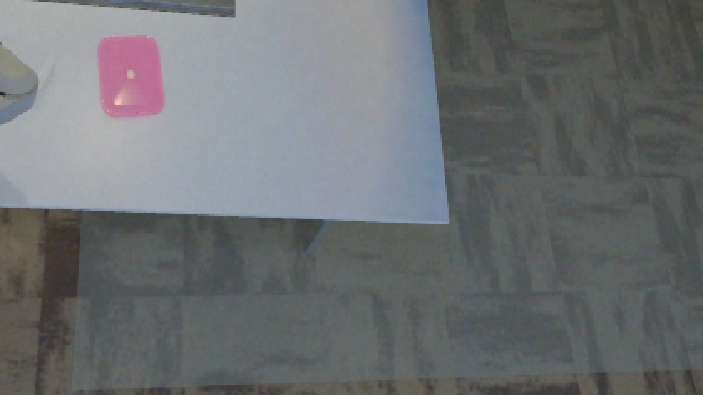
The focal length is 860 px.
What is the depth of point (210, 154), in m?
2.295
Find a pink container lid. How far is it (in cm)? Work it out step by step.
Location: (126, 76)
Opposite edges: (99, 79), (161, 73)
Size in pixels = √((161 - 99)² + (79 - 73)²) = 62 px
Real size ≈ 16.8 cm
Distance from the camera = focal length · real size / size in pixels = 860 · 16.8 / 62 = 233.0 cm
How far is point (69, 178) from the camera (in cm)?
218.9
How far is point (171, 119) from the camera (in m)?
2.318
